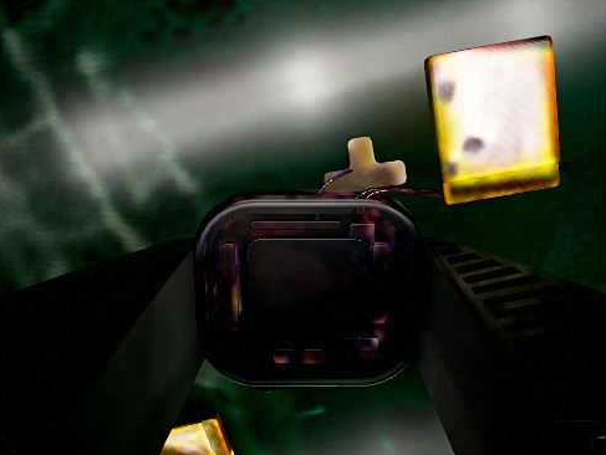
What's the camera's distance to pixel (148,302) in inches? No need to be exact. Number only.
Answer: 3
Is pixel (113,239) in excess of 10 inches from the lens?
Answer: Nope
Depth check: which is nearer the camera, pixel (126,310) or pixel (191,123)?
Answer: pixel (126,310)
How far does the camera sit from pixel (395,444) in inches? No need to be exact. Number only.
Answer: 7
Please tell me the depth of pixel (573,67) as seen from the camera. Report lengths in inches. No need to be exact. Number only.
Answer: 6
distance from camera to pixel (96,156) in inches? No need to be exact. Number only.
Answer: 6
